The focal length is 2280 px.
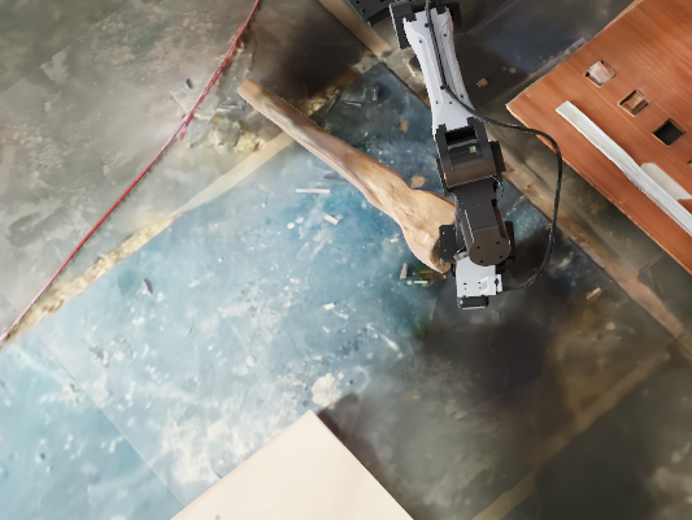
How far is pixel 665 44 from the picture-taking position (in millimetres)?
3317

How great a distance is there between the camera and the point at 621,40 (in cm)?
333.3

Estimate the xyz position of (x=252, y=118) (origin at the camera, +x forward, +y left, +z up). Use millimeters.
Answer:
(3401, 139, 210)

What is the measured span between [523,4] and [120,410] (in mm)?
864

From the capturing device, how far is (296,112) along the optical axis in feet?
10.963

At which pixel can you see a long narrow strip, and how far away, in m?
(622, 163), 3.221 m

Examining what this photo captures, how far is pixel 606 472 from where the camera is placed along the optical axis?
302.2 cm

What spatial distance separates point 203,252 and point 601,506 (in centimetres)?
70.4

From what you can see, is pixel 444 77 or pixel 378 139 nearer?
pixel 444 77

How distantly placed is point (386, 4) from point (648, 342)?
690 mm

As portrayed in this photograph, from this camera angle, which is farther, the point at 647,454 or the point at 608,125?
the point at 608,125

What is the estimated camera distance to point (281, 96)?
11.198 feet

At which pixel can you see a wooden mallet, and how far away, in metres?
[430,208], 3.189 metres

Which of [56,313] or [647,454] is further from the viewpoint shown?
[56,313]

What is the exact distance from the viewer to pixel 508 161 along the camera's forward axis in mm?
3294

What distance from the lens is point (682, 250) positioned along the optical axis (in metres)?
3.143

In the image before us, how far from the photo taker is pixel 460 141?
9.768 ft

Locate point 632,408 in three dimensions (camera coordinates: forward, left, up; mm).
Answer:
(3062, -386, -200)

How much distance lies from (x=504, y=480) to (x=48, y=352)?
68.9cm
